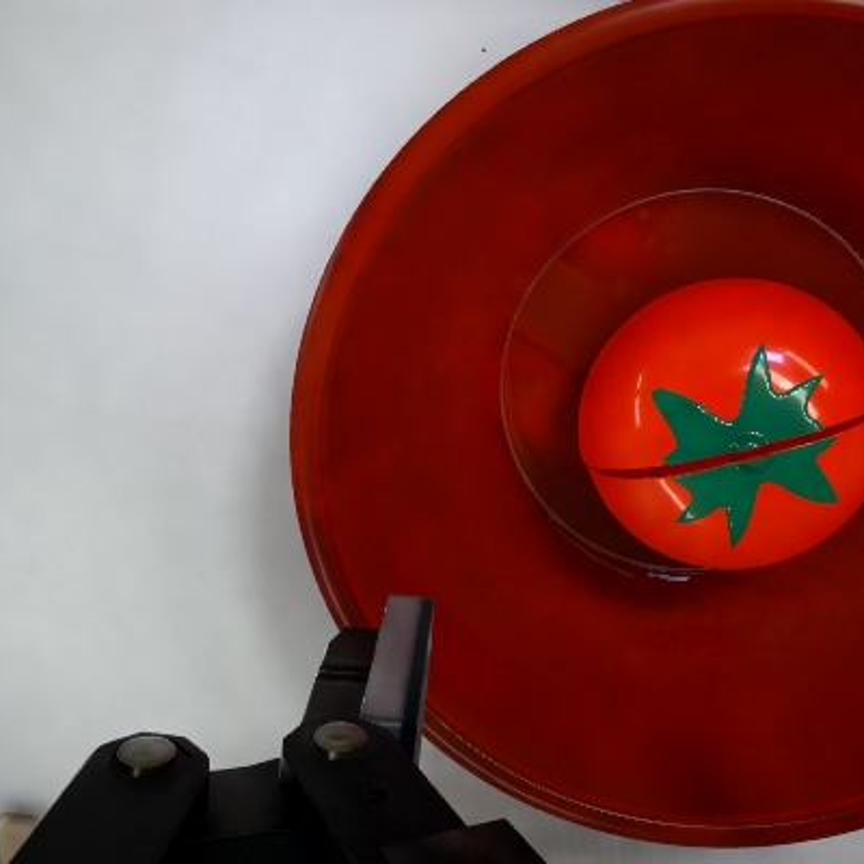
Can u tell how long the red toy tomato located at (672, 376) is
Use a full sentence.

In the real world, the longest dimension of the red toy tomato located at (672, 376) is about 53 mm.

